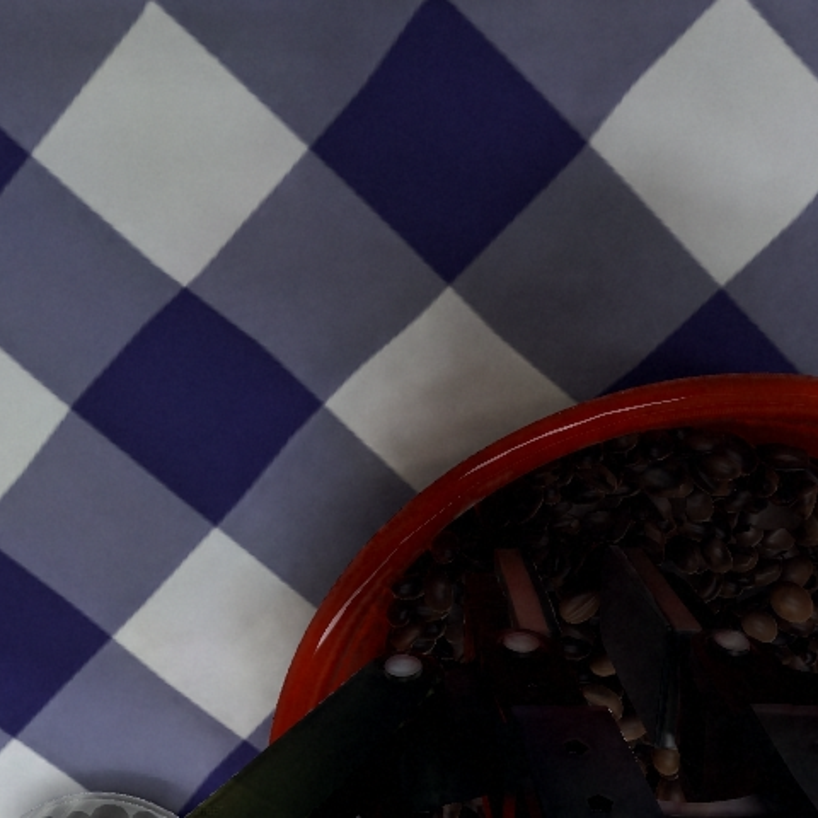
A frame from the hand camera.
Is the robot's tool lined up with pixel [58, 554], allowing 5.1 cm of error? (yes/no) no
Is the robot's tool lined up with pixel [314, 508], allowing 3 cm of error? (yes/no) no
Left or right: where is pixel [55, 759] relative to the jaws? left
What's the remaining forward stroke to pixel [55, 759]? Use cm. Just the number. 2.9
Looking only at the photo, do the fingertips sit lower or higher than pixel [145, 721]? higher
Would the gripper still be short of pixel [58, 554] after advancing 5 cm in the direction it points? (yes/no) no
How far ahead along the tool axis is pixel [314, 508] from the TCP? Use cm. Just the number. 2.8
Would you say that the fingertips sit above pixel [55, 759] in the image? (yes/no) yes
